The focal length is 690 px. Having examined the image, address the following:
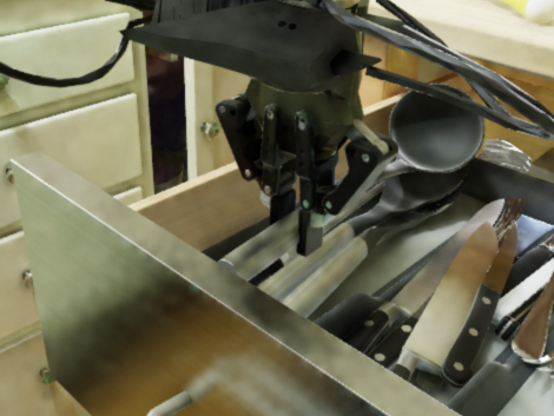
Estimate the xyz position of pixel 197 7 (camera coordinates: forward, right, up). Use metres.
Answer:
(0.382, -0.044, 0.111)

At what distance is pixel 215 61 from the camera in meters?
0.349

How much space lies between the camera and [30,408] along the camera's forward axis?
121.0 cm

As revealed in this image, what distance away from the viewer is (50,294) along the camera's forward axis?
46.0 cm

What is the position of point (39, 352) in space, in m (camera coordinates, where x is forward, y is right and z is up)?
(1.179, -0.405, -0.247)

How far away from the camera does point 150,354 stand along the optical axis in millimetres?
382

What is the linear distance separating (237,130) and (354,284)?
0.574 feet

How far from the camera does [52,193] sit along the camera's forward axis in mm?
402

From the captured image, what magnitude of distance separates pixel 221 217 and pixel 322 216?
13.0cm

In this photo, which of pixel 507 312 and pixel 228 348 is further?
pixel 507 312

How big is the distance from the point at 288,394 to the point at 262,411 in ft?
0.089

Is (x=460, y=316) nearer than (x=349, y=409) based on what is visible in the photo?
No

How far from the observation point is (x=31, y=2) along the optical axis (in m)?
0.949

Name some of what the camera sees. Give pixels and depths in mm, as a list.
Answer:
- dinner fork (532,328): 509 mm

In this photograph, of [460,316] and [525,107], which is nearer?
[525,107]

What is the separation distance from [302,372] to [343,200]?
17.3 cm

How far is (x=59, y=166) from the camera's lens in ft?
1.388

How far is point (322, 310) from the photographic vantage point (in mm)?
541
